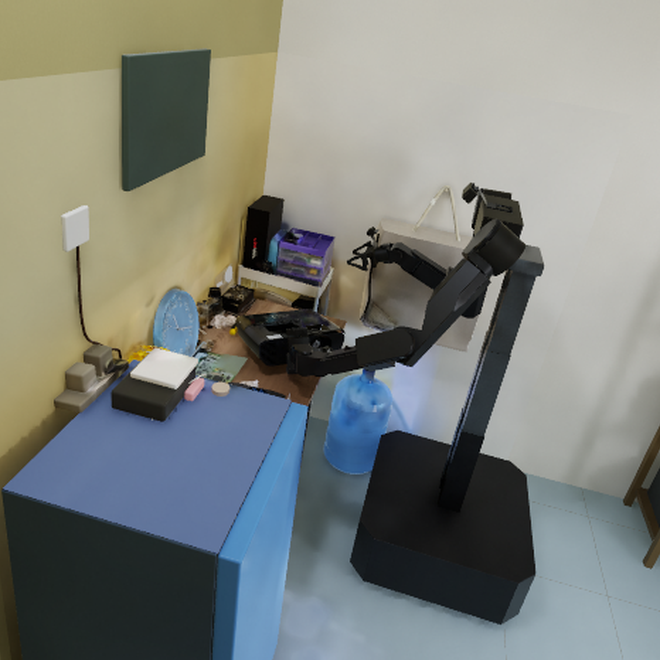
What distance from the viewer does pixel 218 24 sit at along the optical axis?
5.333 ft

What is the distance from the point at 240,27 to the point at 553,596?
7.463ft

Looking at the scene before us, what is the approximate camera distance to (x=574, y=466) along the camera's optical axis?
107.95 inches

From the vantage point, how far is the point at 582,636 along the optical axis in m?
2.123

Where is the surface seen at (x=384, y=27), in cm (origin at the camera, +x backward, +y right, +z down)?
(-205.1, 19.9, -110.1)

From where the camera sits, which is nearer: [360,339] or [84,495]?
[84,495]

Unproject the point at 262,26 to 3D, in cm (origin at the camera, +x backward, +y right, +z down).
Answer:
(-195.2, -23.3, -105.3)

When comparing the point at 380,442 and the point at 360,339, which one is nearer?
the point at 360,339

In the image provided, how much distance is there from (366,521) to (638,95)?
176.0 centimetres

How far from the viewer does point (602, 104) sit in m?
2.020

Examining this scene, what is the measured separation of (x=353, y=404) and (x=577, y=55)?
61.04 inches

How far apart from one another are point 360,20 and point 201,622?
1940 millimetres

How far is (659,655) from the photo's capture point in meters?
2.108

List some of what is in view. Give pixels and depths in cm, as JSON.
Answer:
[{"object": "power strip", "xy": [88, 376], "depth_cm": 134.9}, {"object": "black box", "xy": [159, 398], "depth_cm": 133.0}, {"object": "blue water jug", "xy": [356, 397], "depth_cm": 246.9}, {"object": "round blue clock", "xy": [183, 313], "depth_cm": 182.6}]

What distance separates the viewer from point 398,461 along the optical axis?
2.382 m

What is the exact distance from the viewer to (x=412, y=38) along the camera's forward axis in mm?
2049

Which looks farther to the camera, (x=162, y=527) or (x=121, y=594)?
(x=121, y=594)

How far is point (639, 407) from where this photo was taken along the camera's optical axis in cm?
253.4
